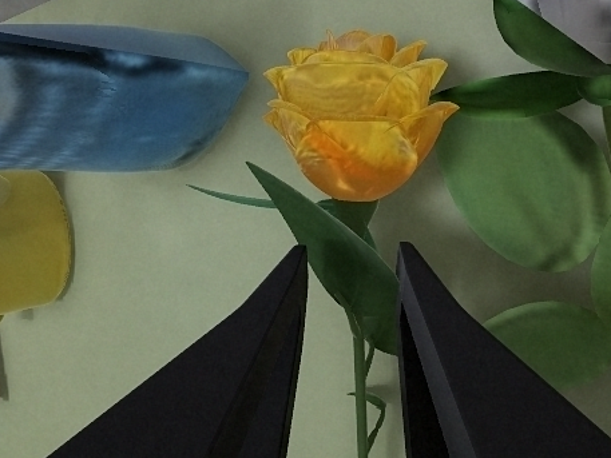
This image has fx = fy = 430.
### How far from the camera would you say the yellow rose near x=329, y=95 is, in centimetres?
Approx. 9.8 centimetres.

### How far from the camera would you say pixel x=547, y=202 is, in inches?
Approx. 4.1 inches.

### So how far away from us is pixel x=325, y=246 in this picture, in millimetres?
Approx. 122 millimetres.

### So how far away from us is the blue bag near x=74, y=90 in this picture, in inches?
Approx. 5.3 inches.

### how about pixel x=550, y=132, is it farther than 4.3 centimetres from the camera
Yes.

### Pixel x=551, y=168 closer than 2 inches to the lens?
No.

